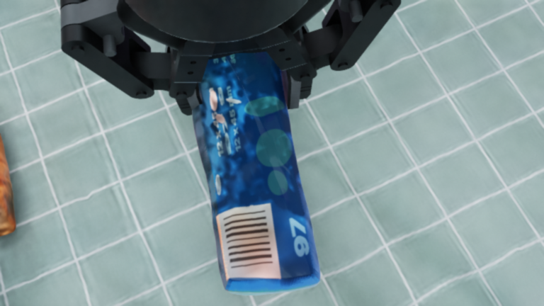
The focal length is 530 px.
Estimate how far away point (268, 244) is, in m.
0.258
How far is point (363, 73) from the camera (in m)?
0.392
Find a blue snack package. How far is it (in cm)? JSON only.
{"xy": [258, 146], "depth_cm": 27.1}
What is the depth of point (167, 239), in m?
0.351
